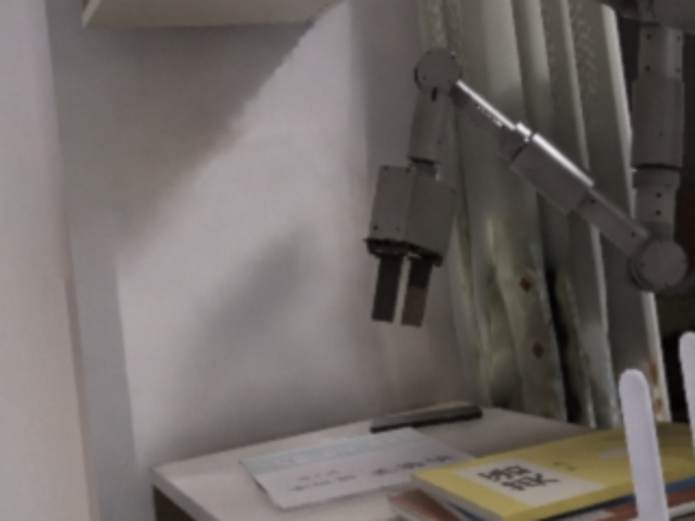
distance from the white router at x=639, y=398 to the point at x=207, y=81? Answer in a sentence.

distance from the white router at x=639, y=398 to the point at x=207, y=81 is roughly 3.6 ft

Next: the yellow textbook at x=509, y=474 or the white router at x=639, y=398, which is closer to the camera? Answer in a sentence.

Depth-wise, of the yellow textbook at x=509, y=474 and the white router at x=639, y=398, the nearer is the white router.

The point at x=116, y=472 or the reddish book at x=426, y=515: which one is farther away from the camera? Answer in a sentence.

Ranking the point at x=116, y=472 and the reddish book at x=426, y=515 by depth, the farther comes out as the point at x=116, y=472.

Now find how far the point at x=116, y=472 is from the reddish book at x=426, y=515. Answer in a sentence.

The estimated distance from the point at x=116, y=472 to the reddish book at x=426, y=515 is 2.0 ft.

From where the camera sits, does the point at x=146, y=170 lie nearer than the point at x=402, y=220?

no

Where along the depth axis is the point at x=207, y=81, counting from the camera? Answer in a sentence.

The point at x=207, y=81 has a depth from the camera of 4.7 ft.

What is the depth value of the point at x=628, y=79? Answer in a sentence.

From the viewpoint of this photo, the point at x=628, y=79 is 7.3 ft away.

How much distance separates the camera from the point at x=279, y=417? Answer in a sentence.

Along the camera's viewing axis, the point at x=279, y=417 is 4.8 ft out.

